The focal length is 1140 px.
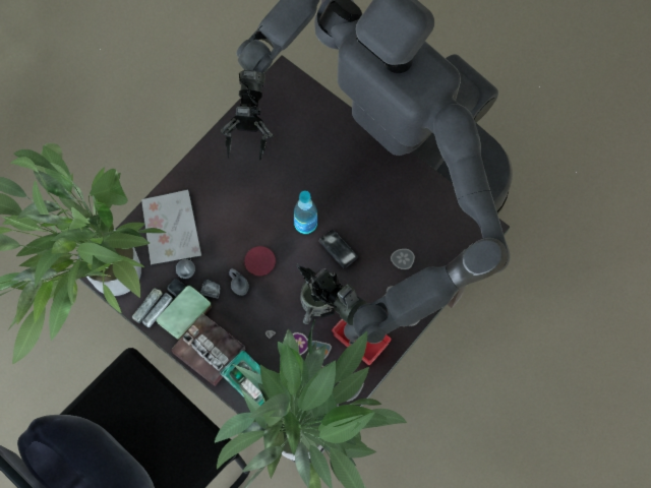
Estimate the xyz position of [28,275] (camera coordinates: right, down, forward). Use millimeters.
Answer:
(-769, 80, 2956)

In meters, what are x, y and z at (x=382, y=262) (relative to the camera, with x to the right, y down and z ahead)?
(0.169, 0.055, 3.344)

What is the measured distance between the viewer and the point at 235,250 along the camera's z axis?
3353mm

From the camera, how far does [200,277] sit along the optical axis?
10.911 feet

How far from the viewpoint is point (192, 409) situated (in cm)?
345.2

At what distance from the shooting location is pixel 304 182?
11.242ft

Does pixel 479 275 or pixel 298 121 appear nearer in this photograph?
pixel 479 275

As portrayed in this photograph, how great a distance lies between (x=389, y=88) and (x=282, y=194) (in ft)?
2.061

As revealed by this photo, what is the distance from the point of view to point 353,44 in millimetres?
2950

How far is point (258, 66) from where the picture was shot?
325.2 cm

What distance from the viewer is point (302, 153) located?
136.17 inches

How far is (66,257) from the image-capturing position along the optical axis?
121.11 inches

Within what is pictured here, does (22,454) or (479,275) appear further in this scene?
(22,454)

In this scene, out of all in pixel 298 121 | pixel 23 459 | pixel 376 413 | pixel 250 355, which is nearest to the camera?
pixel 376 413

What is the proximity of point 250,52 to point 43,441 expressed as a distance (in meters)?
1.217

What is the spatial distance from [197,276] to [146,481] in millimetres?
603

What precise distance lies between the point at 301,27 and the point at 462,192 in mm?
753
